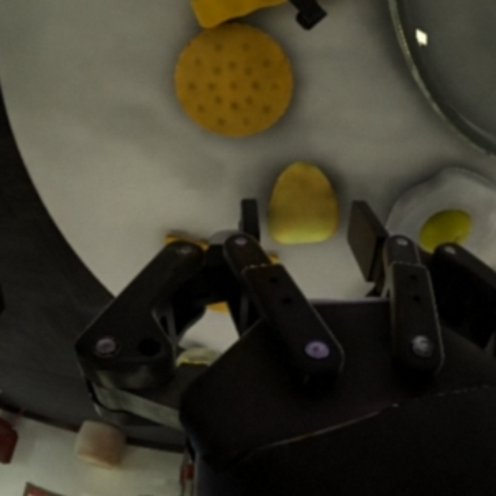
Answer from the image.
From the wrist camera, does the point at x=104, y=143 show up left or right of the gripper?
Left.
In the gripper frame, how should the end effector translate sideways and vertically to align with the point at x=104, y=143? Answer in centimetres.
9.5cm left, 3.3cm up.
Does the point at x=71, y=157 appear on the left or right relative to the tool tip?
Left.
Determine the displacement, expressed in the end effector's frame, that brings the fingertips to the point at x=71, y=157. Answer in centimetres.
11.6cm left, 2.5cm up, 1.3cm forward.
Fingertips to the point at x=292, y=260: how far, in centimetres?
4.4cm.
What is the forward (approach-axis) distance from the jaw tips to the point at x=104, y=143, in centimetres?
0.9cm.
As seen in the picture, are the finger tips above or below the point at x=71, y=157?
Below.
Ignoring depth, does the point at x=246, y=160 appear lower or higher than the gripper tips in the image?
Higher.
